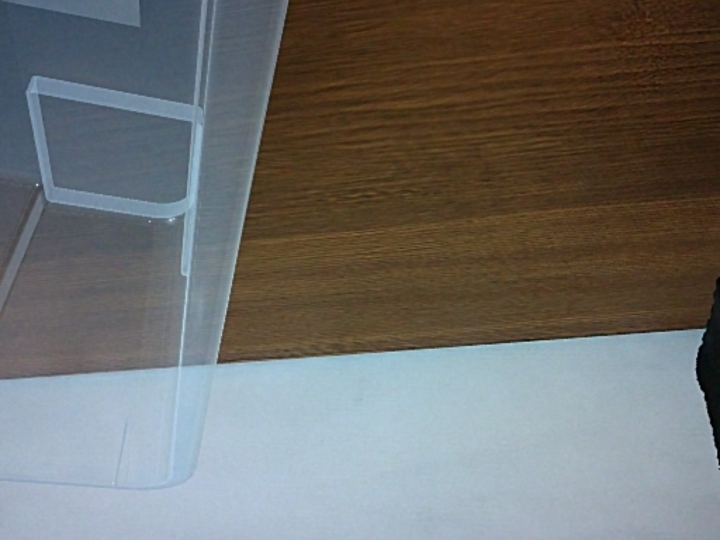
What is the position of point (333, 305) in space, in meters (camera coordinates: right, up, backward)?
(-0.016, -0.022, -0.433)

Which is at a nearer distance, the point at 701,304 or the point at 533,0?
the point at 533,0

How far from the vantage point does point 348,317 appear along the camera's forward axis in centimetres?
44.5

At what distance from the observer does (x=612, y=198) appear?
34.4 centimetres

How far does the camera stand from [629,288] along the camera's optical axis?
1.361ft

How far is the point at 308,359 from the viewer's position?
1.620ft

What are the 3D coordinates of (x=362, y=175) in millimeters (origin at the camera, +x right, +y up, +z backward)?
(1, 45, -329)

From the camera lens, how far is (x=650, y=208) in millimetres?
350

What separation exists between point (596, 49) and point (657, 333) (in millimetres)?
254

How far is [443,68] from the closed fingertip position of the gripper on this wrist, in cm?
20.9

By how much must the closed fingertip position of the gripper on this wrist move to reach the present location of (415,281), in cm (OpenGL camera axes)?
(3.6, -0.3, -32.2)

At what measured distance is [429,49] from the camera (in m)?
0.268

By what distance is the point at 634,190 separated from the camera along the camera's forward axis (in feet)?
1.109

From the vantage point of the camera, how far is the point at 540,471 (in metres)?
0.424

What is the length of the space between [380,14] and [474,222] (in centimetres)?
13.7

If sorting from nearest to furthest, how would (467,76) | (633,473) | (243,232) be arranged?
(467,76), (243,232), (633,473)

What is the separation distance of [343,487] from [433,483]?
0.057 metres

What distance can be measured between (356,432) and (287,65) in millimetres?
265

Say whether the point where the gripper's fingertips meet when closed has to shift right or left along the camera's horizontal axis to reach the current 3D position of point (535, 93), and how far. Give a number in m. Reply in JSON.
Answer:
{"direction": "right", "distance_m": 0.076}

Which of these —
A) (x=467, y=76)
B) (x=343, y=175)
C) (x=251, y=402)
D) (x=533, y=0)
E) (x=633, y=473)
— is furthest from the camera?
(x=251, y=402)

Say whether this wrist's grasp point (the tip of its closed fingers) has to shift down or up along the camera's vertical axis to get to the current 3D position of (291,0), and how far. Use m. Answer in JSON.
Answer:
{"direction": "up", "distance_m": 0.101}

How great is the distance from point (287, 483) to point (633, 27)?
1.089ft

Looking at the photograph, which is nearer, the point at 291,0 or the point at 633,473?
the point at 291,0

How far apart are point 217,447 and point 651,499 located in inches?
10.86

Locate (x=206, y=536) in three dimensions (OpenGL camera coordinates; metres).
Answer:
(-0.098, -0.169, -0.437)

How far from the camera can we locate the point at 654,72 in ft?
0.908

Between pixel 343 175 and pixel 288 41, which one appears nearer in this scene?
pixel 288 41
